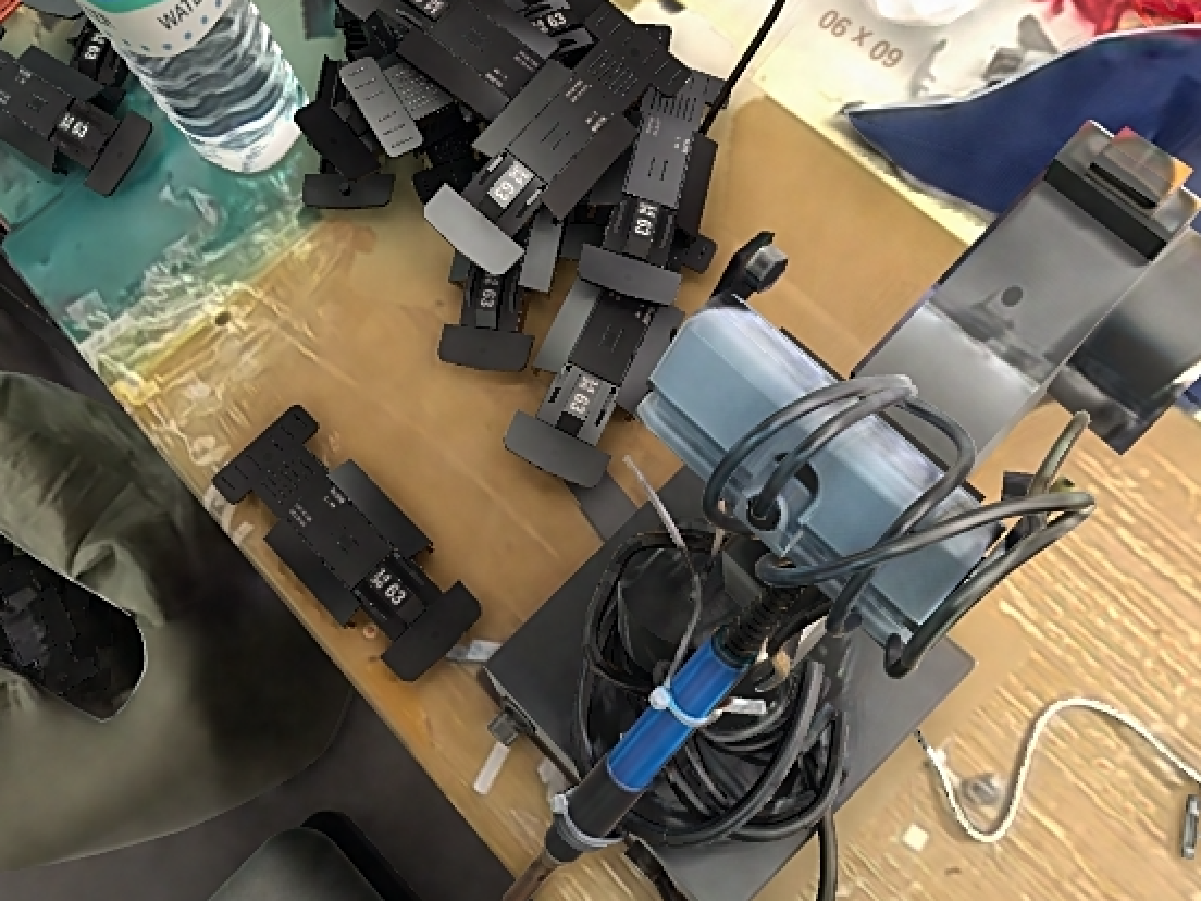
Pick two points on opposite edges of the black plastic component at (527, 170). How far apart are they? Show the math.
Physical size: about 12.8 cm
Edges: (456, 250), (650, 34)
Size in the image = sqrt((650 - 456)^2 + (250 - 34)^2) = 290 px
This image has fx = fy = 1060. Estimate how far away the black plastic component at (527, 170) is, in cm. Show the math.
Distance = focal length * physical size / size in the image = 1060 * 12.8 / 290 = 46.8 cm
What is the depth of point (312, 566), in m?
0.433
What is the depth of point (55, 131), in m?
0.521
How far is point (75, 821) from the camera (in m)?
0.762
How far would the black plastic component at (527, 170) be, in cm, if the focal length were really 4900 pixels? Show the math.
Distance = focal length * physical size / size in the image = 4900 * 12.8 / 290 = 216.3 cm
